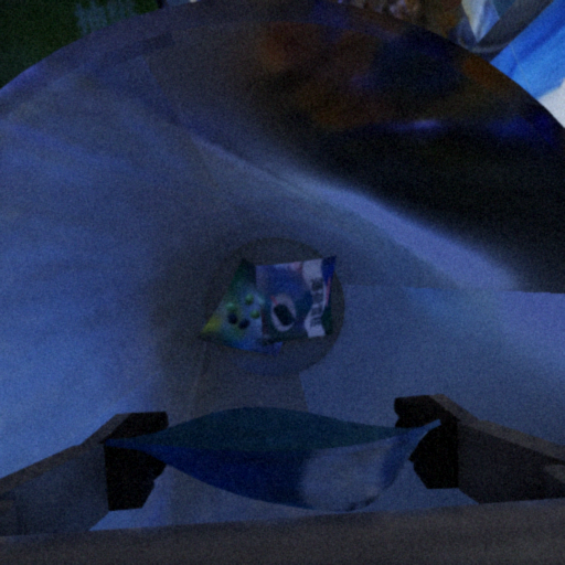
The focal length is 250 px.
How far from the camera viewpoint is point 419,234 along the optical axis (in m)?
0.14

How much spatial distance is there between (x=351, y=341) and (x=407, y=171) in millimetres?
208

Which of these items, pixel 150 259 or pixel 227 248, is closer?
pixel 150 259

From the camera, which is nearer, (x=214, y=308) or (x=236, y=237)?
(x=236, y=237)

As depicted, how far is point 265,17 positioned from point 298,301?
0.743 ft

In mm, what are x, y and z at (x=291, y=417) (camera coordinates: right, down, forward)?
(3, 38, 71)

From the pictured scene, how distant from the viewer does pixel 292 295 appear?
27.0cm

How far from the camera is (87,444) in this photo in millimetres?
63

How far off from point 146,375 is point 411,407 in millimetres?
178

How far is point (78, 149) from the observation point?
8.3 cm

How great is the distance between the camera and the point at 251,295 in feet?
0.93

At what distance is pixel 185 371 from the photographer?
23.1 cm

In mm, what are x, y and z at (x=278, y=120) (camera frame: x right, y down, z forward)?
(-2, -66, 102)

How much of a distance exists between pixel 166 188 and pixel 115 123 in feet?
0.15

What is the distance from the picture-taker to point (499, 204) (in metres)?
0.09

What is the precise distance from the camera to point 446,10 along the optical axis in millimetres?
677

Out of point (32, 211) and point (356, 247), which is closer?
point (32, 211)
